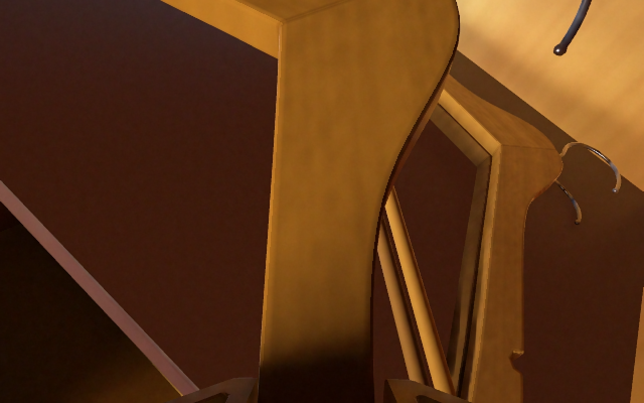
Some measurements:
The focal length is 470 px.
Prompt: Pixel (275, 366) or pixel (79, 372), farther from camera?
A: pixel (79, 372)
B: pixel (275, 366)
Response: A

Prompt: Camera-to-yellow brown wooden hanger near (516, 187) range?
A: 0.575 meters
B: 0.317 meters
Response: B

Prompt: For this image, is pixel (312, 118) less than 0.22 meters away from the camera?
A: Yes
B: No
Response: A

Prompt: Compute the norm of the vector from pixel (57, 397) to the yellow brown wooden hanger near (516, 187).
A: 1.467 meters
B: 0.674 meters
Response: A

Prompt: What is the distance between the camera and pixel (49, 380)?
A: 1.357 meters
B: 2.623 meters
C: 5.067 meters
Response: A

